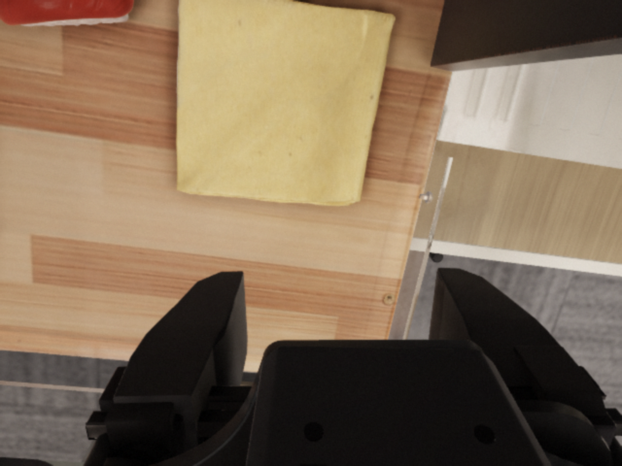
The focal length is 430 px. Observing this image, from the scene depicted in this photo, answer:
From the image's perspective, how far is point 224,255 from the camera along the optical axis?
0.259m

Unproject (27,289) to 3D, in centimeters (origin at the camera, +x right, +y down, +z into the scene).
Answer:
(-16.9, 3.4, 25.8)

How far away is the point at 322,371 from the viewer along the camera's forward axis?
0.047 m

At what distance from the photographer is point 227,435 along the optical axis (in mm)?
56

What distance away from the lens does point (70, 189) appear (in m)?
0.241

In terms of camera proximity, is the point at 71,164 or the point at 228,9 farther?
the point at 71,164

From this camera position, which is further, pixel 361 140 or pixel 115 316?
pixel 115 316

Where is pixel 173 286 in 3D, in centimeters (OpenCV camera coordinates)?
(-8.4, 3.3, 26.3)

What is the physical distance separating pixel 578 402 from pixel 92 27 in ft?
0.814

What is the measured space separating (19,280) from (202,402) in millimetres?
230

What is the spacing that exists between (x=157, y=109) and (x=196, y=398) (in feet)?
0.623

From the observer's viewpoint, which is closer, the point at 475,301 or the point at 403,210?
the point at 475,301

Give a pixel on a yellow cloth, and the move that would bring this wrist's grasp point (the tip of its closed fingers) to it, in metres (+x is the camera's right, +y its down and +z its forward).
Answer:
[253,85], offset (-0.037, -0.095, 0.096)

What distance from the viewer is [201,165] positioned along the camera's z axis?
0.766ft

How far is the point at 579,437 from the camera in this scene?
6.8 cm

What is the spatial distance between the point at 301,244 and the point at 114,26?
150 mm

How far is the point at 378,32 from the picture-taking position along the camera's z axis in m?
0.217

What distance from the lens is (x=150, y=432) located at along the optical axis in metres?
0.074
